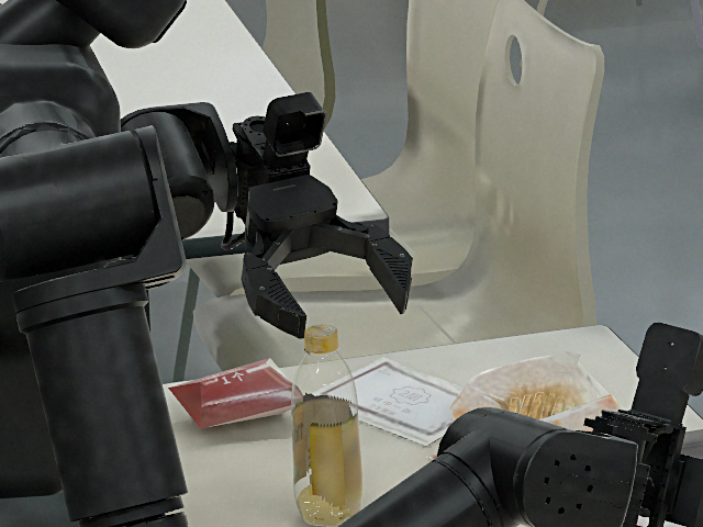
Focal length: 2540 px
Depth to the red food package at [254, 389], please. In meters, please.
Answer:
2.53 m
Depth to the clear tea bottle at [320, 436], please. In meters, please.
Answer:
2.28 m
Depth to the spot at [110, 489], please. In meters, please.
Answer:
1.74 m
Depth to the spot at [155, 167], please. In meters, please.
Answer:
1.77 m
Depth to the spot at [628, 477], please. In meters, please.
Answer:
1.85 m
